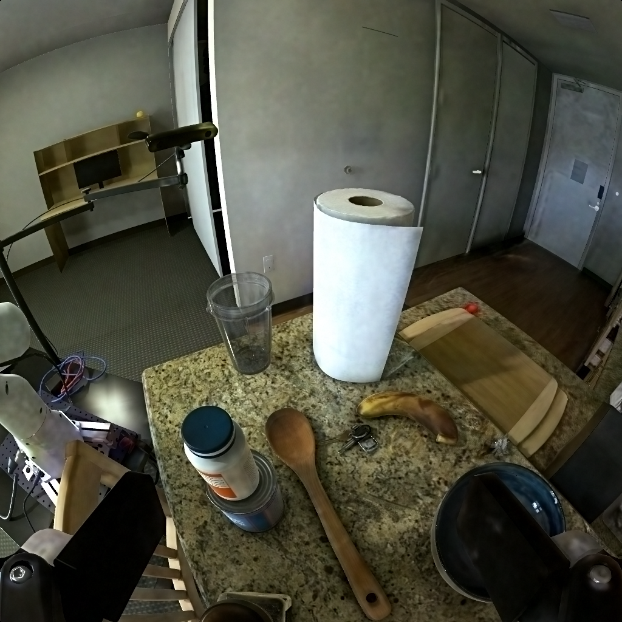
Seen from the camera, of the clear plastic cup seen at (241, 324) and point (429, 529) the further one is the clear plastic cup seen at (241, 324).
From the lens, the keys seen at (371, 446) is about 403 mm away.
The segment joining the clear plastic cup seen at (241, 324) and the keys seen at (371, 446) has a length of 259 mm.
